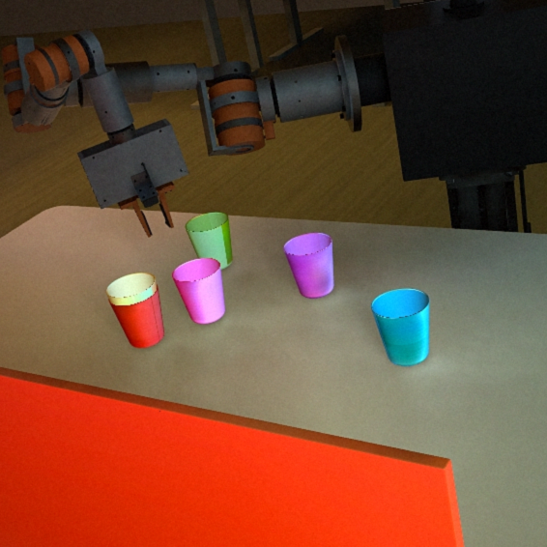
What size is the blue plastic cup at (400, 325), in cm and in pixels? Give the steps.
True size ~ 10.2 cm
Edge pixels: (400, 287), (400, 365)
Size in the image = 365 - 287 = 78 px
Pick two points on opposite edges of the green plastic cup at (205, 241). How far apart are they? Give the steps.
True size ~ 6.7 cm
Edge pixels: (191, 243), (230, 239)
Size in the image = sqrt((230 - 191)**2 + (243 - 239)**2) = 39 px
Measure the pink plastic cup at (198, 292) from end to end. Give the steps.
True size ~ 10.3 cm
Edge pixels: (195, 259), (202, 323)
Size in the image = sqrt((202 - 195)**2 + (323 - 259)**2) = 64 px
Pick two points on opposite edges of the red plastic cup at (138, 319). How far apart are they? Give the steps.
True size ~ 6.3 cm
Edge pixels: (120, 325), (161, 313)
Size in the image = sqrt((161 - 120)**2 + (325 - 313)**2) = 43 px
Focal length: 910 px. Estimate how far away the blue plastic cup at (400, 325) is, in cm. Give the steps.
Depth = focal length * true size / size in the image = 910 * 10.2 / 78 = 119.0 cm
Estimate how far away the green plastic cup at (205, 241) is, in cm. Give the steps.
Depth = focal length * true size / size in the image = 910 * 6.7 / 39 = 156.3 cm
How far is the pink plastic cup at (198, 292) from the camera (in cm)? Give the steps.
Depth = focal length * true size / size in the image = 910 * 10.3 / 64 = 146.5 cm
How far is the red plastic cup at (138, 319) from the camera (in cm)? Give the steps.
Depth = focal length * true size / size in the image = 910 * 6.3 / 43 = 133.3 cm
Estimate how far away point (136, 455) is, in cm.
58.0
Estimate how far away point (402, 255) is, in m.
1.475
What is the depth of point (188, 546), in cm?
60.2
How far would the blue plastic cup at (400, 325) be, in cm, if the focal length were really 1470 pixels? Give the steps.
Depth = focal length * true size / size in the image = 1470 * 10.2 / 78 = 192.2 cm
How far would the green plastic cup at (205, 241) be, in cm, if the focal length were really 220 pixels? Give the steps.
Depth = focal length * true size / size in the image = 220 * 6.7 / 39 = 37.8 cm
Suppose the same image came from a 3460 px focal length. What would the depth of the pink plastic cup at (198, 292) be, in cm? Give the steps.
Depth = focal length * true size / size in the image = 3460 * 10.3 / 64 = 556.8 cm
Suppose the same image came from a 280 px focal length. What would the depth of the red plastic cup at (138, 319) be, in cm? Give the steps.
Depth = focal length * true size / size in the image = 280 * 6.3 / 43 = 41.0 cm
